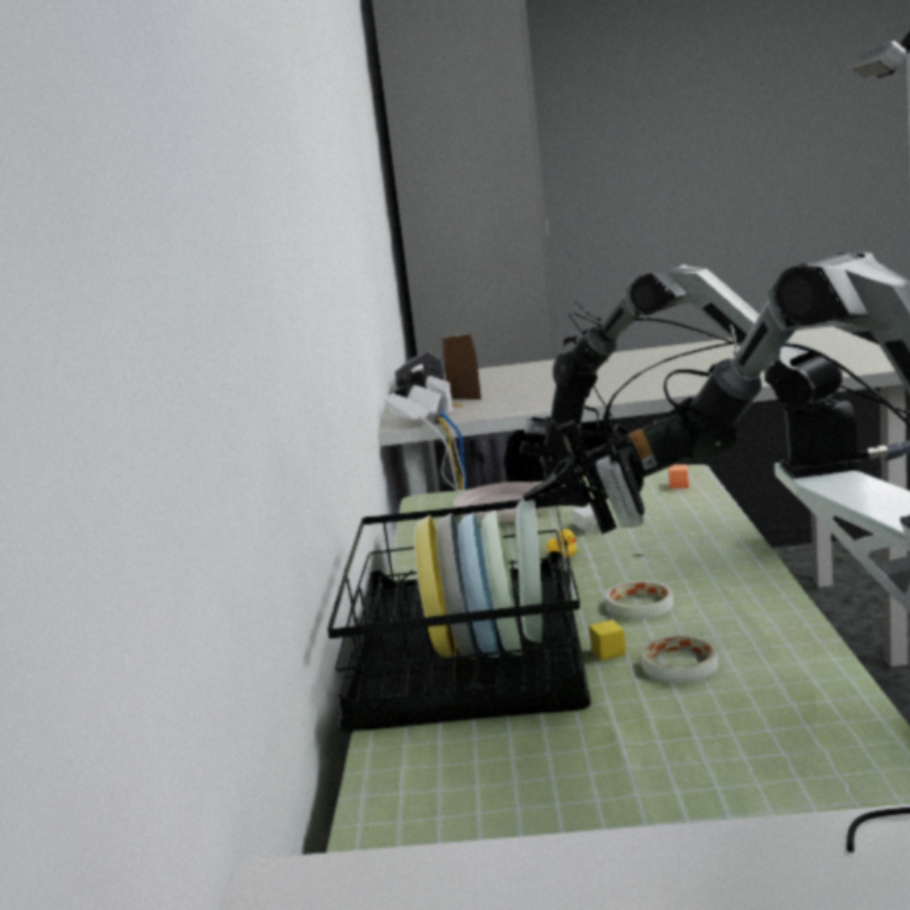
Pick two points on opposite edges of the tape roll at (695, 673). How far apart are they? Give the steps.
True span ≈ 8.9 cm
Edges: (641, 658), (717, 658)
Apparent span = 717 - 641 = 76 px
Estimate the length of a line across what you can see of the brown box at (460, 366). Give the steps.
True span ≈ 15.3 cm
Edges: (457, 335), (465, 399)
Apparent span = √((465 - 457)² + (399 - 335)²) = 64 px
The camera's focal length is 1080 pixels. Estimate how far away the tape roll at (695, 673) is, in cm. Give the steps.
Distance = focal length · true span / apparent span = 1080 · 8.9 / 76 = 126.5 cm
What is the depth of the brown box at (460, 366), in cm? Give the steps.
Distance = focal length · true span / apparent span = 1080 · 15.3 / 64 = 258.2 cm
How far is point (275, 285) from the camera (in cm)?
133.6
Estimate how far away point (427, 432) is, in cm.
233.4
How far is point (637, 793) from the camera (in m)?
1.062
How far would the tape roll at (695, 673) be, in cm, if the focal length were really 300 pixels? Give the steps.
Distance = focal length · true span / apparent span = 300 · 8.9 / 76 = 35.1 cm
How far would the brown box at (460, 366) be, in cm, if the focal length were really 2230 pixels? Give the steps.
Distance = focal length · true span / apparent span = 2230 · 15.3 / 64 = 533.1 cm
